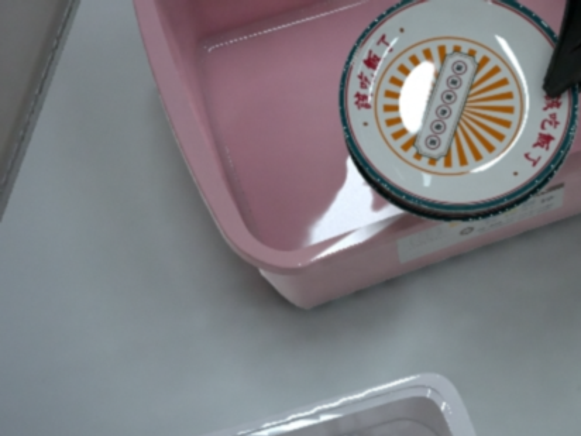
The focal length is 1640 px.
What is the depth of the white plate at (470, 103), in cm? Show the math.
True span ≈ 17.8 cm
Edges: (338, 105), (577, 105)
Span in pixels = 577 - 338 = 239 px
Depth = focal length × true span / span in pixels = 1640 × 17.8 / 239 = 122.1 cm
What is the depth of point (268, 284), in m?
1.407
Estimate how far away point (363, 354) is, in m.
1.384
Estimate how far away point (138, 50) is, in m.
1.489
